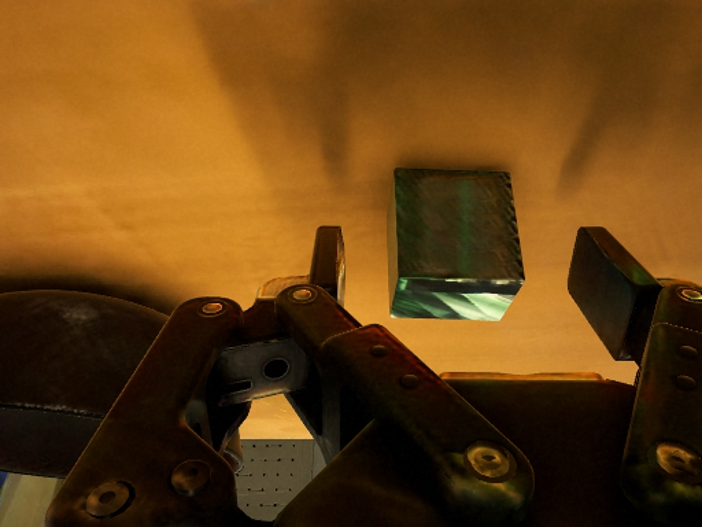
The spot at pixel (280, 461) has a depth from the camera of 1.025 m.
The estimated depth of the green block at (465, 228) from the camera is 0.171 m.
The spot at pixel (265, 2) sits 0.132 m from the camera.
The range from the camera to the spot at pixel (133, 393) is 0.092 m.
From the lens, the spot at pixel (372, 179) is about 0.188 m away.
